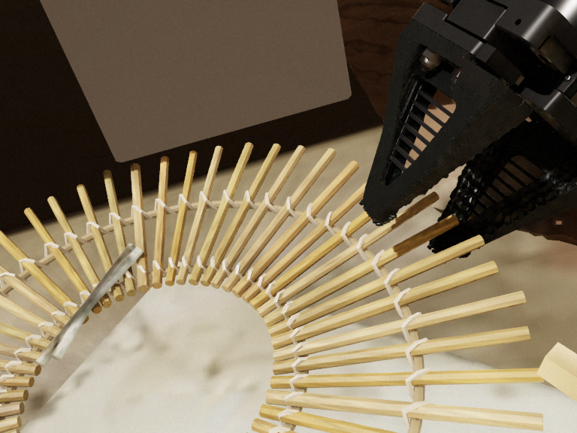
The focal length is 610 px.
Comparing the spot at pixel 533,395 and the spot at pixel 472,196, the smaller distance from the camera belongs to the spot at pixel 533,395.
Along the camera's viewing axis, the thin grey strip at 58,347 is 285 mm out.
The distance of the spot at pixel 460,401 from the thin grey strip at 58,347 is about 180 mm.
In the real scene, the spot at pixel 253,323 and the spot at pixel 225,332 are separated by 14 mm, point to point.
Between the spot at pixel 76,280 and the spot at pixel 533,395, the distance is 225 mm.
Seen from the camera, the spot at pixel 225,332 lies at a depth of 290 mm.
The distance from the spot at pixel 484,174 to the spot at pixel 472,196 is 12 mm.
